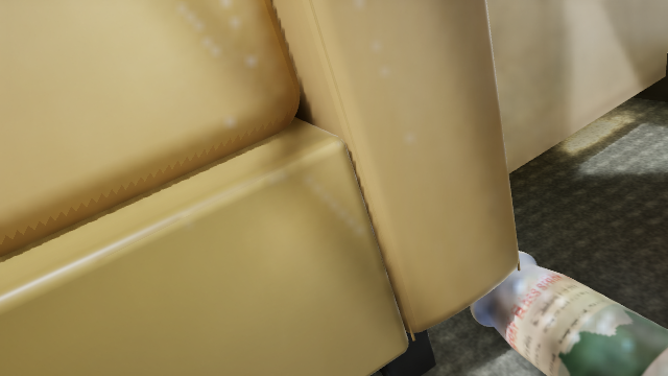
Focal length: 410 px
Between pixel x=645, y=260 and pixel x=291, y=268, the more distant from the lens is pixel x=645, y=260.
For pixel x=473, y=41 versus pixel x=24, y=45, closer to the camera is pixel x=24, y=45.
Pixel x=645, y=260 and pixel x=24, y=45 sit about 55.1 cm from each other.
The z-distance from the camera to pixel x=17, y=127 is 18.0 cm.
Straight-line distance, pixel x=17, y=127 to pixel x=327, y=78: 14.1 cm.
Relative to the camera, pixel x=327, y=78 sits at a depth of 20.2 cm.
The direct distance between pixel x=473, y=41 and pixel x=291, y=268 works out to 15.7 cm.
